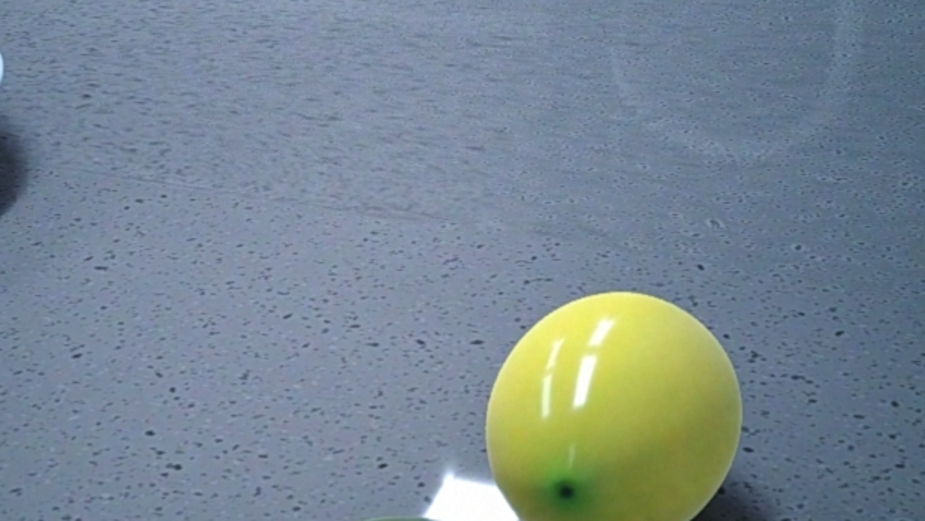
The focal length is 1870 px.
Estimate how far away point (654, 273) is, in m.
0.575
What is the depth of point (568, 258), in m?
0.585
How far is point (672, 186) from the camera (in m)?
0.638
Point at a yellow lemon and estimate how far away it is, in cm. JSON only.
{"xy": [639, 428], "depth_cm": 39.9}
